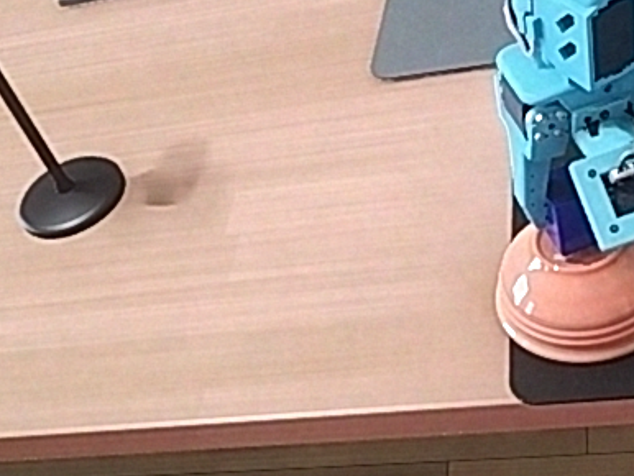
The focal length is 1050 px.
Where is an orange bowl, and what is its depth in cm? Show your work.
Pixel: (629, 288)
Endpoints: (584, 362), (593, 246)
Size in pixels = sqrt((593 - 584)^2 + (362 - 246)^2) = 116 px
Real size ≈ 6.2 cm
Distance from the camera = focal length * real size / size in pixels = 1050 * 6.2 / 116 = 56.1 cm
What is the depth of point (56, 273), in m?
0.74
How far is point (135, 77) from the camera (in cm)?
87.7
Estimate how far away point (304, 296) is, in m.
0.66
